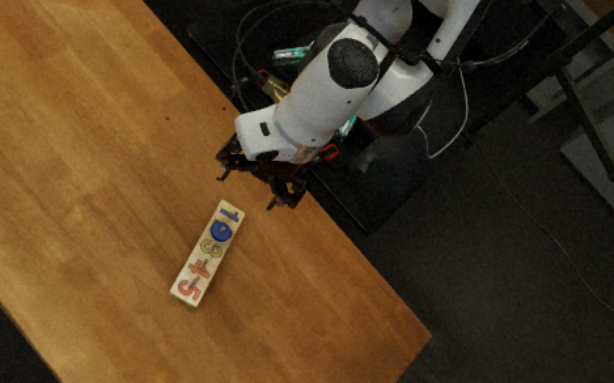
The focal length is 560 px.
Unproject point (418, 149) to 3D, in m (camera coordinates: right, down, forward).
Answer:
(0.270, -0.102, 1.398)

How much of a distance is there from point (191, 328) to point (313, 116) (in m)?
0.446

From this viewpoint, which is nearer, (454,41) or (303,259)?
(454,41)

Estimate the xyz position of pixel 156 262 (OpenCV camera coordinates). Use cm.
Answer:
(-26.2, 12.3, 96.4)

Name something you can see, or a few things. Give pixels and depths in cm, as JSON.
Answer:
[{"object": "wooden holder", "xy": [189, 289], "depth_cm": 95.6}]

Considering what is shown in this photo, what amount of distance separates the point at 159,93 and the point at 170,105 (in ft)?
0.112

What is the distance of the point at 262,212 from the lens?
1.112 metres

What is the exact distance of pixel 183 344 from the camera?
921 mm

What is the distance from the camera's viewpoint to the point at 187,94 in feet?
3.805

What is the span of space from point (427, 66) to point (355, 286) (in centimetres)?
52.1

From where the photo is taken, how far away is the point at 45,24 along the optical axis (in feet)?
3.543

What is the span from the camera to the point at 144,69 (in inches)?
44.83

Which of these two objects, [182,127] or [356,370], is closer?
[356,370]

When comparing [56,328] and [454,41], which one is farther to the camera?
[56,328]

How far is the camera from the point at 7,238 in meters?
0.868

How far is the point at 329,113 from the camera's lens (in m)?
0.702

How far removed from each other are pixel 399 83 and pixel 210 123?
0.506 meters

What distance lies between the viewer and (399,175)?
132.8 cm
